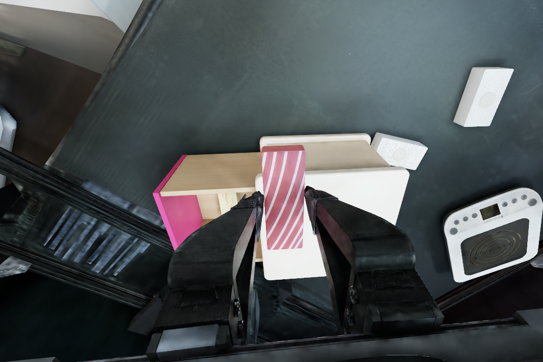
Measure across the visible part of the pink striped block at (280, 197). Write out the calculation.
Physical size: about 2.5 cm
Opposite edges: (263, 198), (304, 196)
Apparent size = sqrt((304 - 263)^2 + (198 - 196)^2) = 41 px
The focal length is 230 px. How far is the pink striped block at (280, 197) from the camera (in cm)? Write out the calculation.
Depth = focal length * physical size / apparent size = 230 * 2.5 / 41 = 14.0 cm
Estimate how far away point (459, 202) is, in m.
0.396
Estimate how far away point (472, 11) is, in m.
0.257
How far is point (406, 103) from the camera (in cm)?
30.3
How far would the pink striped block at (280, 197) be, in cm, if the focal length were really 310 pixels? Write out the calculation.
Depth = focal length * physical size / apparent size = 310 * 2.5 / 41 = 18.9 cm
